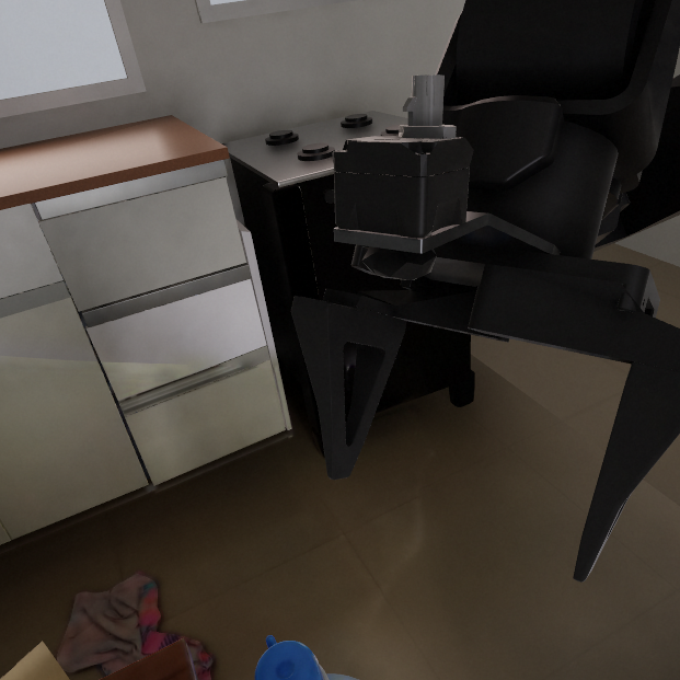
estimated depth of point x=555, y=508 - 1.5 m
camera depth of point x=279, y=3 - 1.8 m
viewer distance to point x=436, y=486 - 1.7 m
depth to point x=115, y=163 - 1.3 m
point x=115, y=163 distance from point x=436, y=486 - 1.2 m
